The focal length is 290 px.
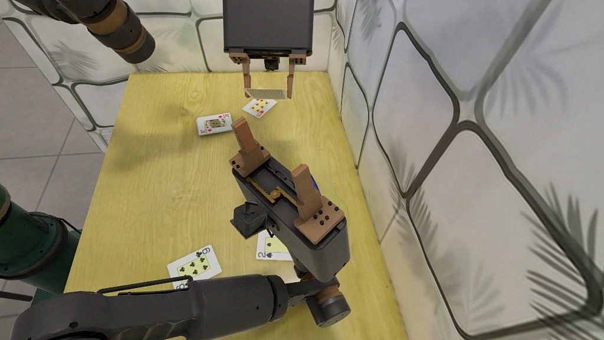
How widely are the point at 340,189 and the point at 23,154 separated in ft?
5.90

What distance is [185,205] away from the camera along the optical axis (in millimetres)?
629

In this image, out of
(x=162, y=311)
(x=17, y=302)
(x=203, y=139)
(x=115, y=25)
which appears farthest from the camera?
(x=17, y=302)

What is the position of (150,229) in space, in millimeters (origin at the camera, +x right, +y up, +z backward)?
(-308, -122, -591)

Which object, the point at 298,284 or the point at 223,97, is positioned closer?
the point at 298,284

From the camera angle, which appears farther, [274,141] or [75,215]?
[75,215]

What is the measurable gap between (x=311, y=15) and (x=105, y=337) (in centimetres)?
47.0

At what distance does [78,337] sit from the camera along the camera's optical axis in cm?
21.9

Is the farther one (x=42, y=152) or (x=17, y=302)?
(x=42, y=152)

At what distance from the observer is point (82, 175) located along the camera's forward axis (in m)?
1.50

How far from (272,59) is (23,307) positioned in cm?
141.6

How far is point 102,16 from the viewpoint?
0.42 meters

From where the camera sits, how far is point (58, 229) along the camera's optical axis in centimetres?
64.0

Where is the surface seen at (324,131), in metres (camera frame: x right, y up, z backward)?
(0.060, 0.103, -0.788)

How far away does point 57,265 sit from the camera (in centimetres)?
64.6

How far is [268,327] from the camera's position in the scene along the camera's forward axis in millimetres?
504

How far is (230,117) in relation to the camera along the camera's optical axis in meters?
0.80

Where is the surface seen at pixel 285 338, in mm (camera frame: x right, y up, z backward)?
(-28, -288, -496)

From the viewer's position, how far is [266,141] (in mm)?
753

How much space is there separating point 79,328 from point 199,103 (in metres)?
0.69

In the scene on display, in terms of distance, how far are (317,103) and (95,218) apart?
0.61 metres

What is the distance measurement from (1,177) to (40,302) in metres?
1.80

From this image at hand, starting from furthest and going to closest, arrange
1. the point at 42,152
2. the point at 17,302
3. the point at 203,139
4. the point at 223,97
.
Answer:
the point at 42,152 > the point at 17,302 > the point at 223,97 > the point at 203,139
